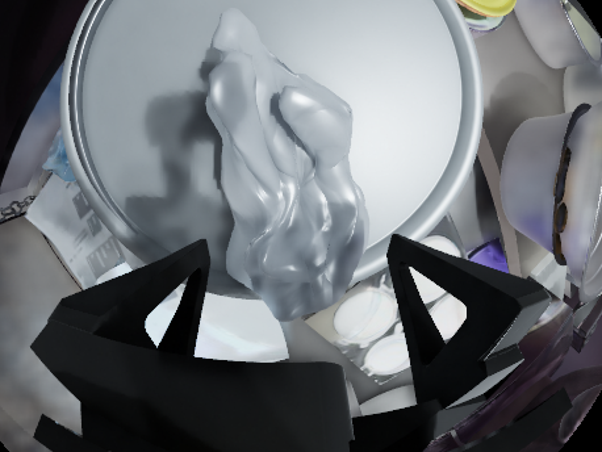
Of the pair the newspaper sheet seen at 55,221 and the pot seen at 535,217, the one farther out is the newspaper sheet.
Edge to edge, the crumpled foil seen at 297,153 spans seven centimetres.
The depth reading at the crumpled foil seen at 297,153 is thirteen centimetres.
